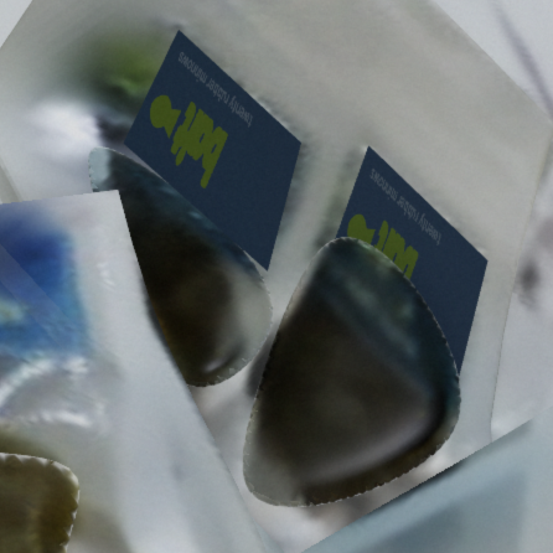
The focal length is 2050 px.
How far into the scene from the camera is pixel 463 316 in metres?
0.43

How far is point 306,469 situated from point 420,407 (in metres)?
0.03

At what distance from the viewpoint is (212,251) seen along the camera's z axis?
433 millimetres

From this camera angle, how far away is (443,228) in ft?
1.48

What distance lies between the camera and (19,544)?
1.086 ft

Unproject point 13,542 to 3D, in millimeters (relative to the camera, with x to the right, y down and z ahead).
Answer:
(-43, 43, 331)

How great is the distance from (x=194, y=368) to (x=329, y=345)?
0.03m

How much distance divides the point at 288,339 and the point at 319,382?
1.4 cm

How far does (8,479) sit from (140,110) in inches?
5.68

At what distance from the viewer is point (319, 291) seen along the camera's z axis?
0.42 metres

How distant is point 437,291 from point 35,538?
132 mm

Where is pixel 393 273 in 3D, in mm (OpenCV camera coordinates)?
(25, -1, 432)

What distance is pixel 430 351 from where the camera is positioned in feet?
1.36

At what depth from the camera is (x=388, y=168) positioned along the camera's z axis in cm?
46.5

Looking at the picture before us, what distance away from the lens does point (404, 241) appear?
0.45m

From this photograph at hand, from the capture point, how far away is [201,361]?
1.337 ft

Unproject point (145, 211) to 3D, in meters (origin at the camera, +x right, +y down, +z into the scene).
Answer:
(-0.028, -0.014, 0.440)

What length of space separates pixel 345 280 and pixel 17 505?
0.11m
